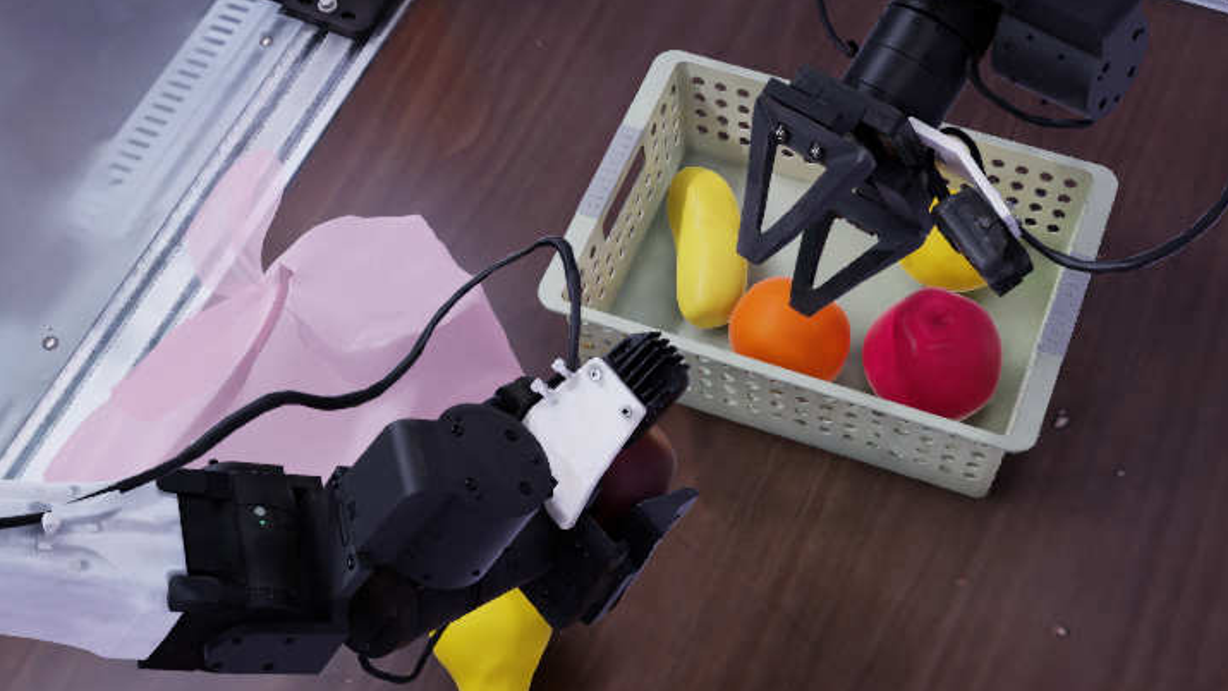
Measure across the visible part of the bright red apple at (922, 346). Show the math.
Physical size: about 8.1 cm
Endpoints: (868, 330), (1001, 370)
Size in pixels = sqrt((1001 - 868)^2 + (370 - 330)^2) = 139 px
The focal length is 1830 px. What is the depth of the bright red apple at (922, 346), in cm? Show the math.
Depth = focal length * physical size / size in pixels = 1830 * 8.1 / 139 = 106.6 cm
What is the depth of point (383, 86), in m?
1.27
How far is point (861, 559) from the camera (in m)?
1.06
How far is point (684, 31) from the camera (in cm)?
128.5
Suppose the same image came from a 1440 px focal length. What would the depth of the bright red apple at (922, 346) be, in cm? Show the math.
Depth = focal length * physical size / size in pixels = 1440 * 8.1 / 139 = 83.9 cm
